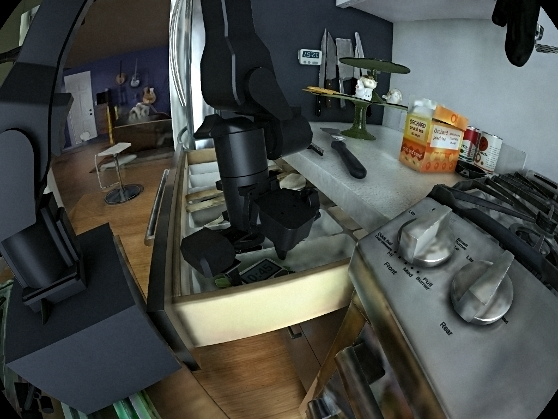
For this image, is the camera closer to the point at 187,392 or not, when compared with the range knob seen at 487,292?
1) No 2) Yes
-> 1)
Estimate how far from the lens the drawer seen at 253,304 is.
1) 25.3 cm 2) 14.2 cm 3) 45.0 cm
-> 1)
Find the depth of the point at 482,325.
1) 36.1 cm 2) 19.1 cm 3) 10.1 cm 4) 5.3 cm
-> 3)
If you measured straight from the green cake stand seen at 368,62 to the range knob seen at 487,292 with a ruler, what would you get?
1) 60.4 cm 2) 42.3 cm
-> 1)
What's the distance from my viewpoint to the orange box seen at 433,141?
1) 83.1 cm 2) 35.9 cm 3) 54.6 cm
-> 2)
